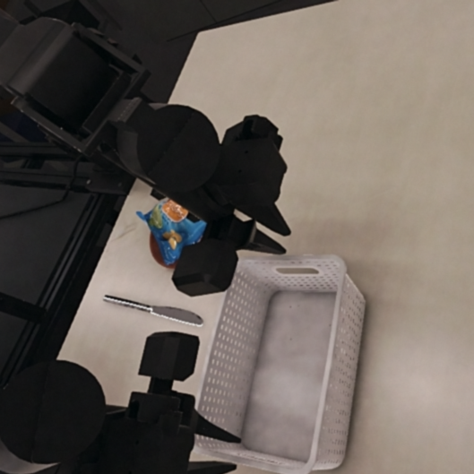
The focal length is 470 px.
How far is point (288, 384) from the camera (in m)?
0.558
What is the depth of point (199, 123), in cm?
31.7
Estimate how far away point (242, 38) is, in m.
0.898
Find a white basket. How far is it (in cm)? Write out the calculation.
Location: (280, 408)
Edges: (207, 350), (356, 371)
Span in pixels = √((356 - 207)² + (371 - 350)²) = 150 px
Actual span ≈ 16.8 cm
Depth = focal length · actual span / span in pixels = 470 · 16.8 / 150 = 52.6 cm
